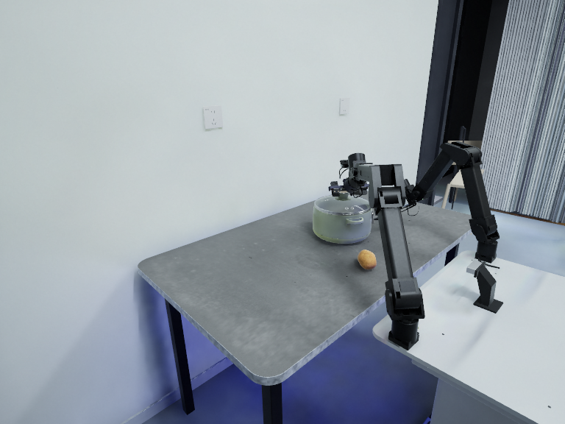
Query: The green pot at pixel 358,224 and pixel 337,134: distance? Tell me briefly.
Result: Roughly 0.77 m in a straight line.
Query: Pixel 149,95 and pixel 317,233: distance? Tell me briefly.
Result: Roughly 0.81 m in a straight line.
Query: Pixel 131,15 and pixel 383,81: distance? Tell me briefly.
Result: Roughly 1.53 m in a straight line.
